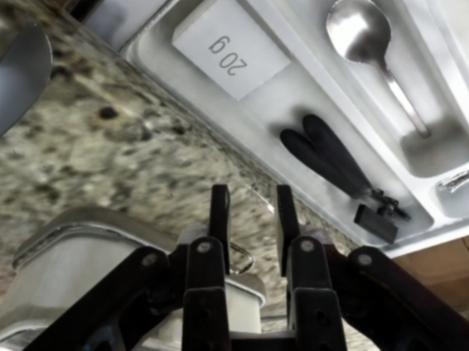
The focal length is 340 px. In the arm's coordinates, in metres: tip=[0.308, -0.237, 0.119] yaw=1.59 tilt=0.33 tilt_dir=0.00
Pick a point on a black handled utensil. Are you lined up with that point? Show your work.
Black handled utensil: at (330, 156)
Spot straight below the gripper: (249, 66)
Offset right in the image ~ 0.077 m
Offset up in the image ~ -0.095 m
Image right, in the arm's axes = (cos(yaw), sin(yaw)) = (cos(1.59), sin(1.59)) = (-0.019, 1.000)
Image up, in the arm's axes = (-sin(yaw), cos(yaw)) = (-1.000, -0.019)
Move = offset right * image right + offset up * image up = 0.077 * (-0.019, 1.000) + (-0.095) * (-1.000, -0.019) = (0.094, 0.079) m
Goal = tip + move = (0.308, -0.237) + (0.094, 0.079) = (0.402, -0.158) m
Distance to move = sqrt(0.094**2 + 0.079**2) = 0.123 m
Lined up (within 0.02 m)? 0.123 >= 0.02, so no
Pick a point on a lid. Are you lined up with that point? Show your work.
Lid: at (129, 225)
Spot straight below the gripper: (249, 66)
Offset right in the image ~ -0.075 m
Offset up in the image ~ -0.055 m
Image right, in the arm's axes = (cos(yaw), sin(yaw)) = (cos(1.59), sin(1.59)) = (-0.019, 1.000)
Image up, in the arm's axes = (-sin(yaw), cos(yaw)) = (-1.000, -0.019)
Move = offset right * image right + offset up * image up = -0.075 * (-0.019, 1.000) + (-0.055) * (-1.000, -0.019) = (0.056, -0.074) m
Goal = tip + move = (0.308, -0.237) + (0.056, -0.074) = (0.364, -0.311) m
Distance to move = sqrt(0.056**2 + (-0.074)**2) = 0.093 m
Lined up (within 0.02 m)? 0.093 >= 0.02, so no
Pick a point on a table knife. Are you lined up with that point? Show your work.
Table knife: at (9, 76)
Spot straight below the gripper: (249, 66)
Offset right in the image ~ -0.103 m
Offset up in the image ~ 0.052 m (as if seen from straight overhead; perspective puts the point's pixel below the landing spot)
Image right, in the arm's axes = (cos(yaw), sin(yaw)) = (cos(1.59), sin(1.59)) = (-0.019, 1.000)
Image up, in the arm's axes = (-sin(yaw), cos(yaw)) = (-1.000, -0.019)
Move = offset right * image right + offset up * image up = -0.103 * (-0.019, 1.000) + 0.052 * (-1.000, -0.019) = (-0.050, -0.104) m
Goal = tip + move = (0.308, -0.237) + (-0.050, -0.104) = (0.258, -0.341) m
Distance to move = sqrt((-0.050)**2 + (-0.104)**2) = 0.115 m
Lined up (within 0.02 m)? 0.115 >= 0.02, so no
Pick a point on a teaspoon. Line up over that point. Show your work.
Teaspoon: at (365, 24)
Spot straight below the gripper: (249, 66)
Offset right in the image ~ 0.080 m
Offset up in the image ~ 0.022 m
Image right, in the arm's axes = (cos(yaw), sin(yaw)) = (cos(1.59), sin(1.59)) = (-0.019, 1.000)
Image up, in the arm's axes = (-sin(yaw), cos(yaw)) = (-1.000, -0.019)
Move = offset right * image right + offset up * image up = 0.080 * (-0.019, 1.000) + 0.022 * (-1.000, -0.019) = (-0.024, 0.080) m
Goal = tip + move = (0.308, -0.237) + (-0.024, 0.080) = (0.284, -0.157) m
Distance to move = sqrt((-0.024)**2 + 0.080**2) = 0.084 m
Lined up to begin with (within 0.02 m)? 0.084 >= 0.02, so no
